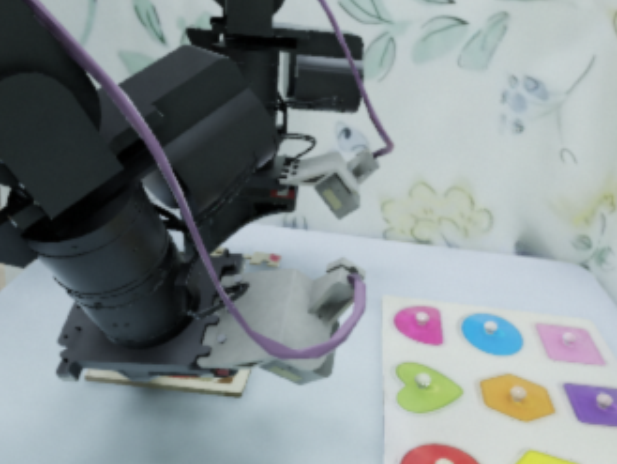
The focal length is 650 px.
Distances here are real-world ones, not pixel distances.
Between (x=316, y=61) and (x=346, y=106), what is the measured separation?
1.85 inches

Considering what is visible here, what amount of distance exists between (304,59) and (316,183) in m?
0.11

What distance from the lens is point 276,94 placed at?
1.913ft

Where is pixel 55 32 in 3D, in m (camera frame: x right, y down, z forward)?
(-0.093, -0.076, 0.271)

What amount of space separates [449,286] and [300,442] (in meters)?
0.31

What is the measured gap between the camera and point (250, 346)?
1.225 feet

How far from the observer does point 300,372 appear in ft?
1.25

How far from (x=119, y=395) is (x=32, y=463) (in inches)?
2.96

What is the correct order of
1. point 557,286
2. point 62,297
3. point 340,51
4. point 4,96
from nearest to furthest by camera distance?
point 4,96, point 340,51, point 62,297, point 557,286

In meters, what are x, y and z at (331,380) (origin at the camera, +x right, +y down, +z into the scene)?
(0.021, 0.118, 0.521)

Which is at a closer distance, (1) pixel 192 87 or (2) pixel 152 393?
(1) pixel 192 87

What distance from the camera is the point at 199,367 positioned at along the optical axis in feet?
1.26

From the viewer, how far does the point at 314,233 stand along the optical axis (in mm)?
808

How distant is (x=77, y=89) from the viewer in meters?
0.28

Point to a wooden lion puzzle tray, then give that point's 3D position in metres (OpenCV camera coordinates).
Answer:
(186, 387), at (-0.083, 0.112, 0.495)

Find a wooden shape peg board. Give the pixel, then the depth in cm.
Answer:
(467, 382), 50.7 cm

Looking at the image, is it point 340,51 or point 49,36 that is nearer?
point 49,36

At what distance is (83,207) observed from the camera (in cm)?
31.7

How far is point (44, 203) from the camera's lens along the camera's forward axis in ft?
0.94
